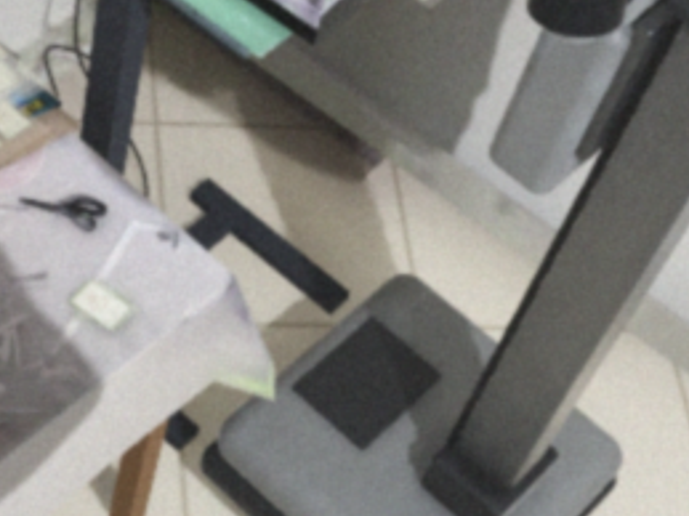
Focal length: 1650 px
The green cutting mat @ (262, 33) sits 196 cm from the camera.
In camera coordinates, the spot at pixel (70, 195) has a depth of 210 cm.
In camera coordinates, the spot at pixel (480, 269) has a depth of 305 cm.
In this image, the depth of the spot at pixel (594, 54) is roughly 180 cm.
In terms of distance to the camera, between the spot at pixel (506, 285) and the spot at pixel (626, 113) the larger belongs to the spot at pixel (506, 285).
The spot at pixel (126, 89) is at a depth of 222 cm.
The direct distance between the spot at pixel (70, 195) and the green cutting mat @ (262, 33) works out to 34 cm.
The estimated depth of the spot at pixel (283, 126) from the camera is 315 cm.
